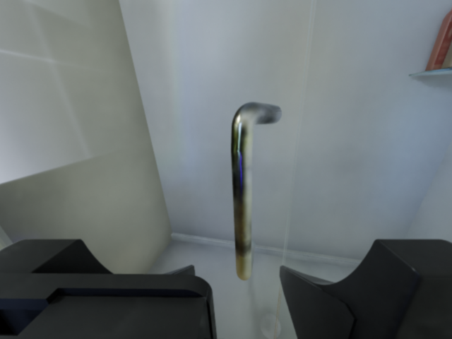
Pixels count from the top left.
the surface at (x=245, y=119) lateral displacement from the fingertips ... Right 0.6 centimetres
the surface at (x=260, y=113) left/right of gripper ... Right
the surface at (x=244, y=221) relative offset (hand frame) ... Right 0.6 centimetres; up 2.7 centimetres; forward 3.1 centimetres
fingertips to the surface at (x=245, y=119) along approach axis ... 2.6 centimetres
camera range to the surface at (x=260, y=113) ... 13.1 centimetres
